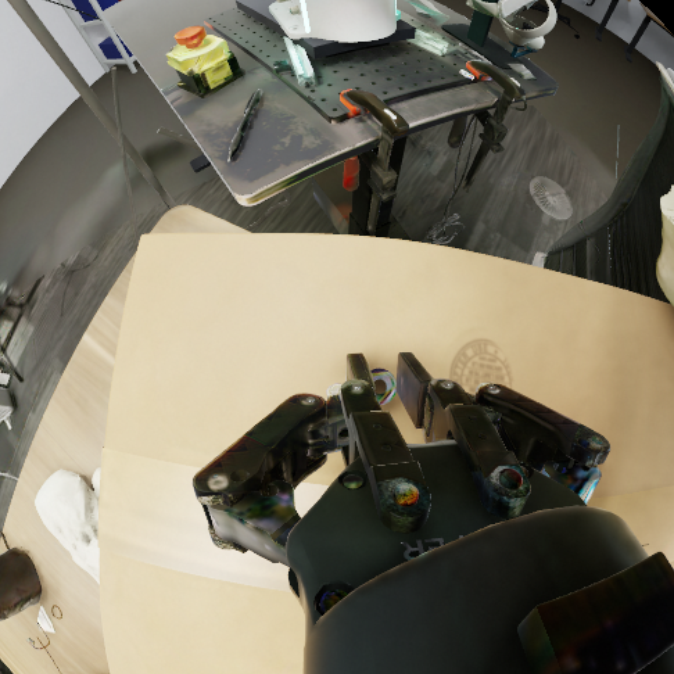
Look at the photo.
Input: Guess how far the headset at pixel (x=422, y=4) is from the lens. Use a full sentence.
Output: Along the camera's viewing axis, the headset at pixel (x=422, y=4) is 30.2 cm out.
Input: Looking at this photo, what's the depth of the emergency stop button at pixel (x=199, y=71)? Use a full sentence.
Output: Seen from the camera, the emergency stop button at pixel (x=199, y=71) lies at a depth of 35.2 cm.
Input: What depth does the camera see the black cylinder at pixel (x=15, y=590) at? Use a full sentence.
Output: Along the camera's viewing axis, the black cylinder at pixel (x=15, y=590) is 28.3 cm out.
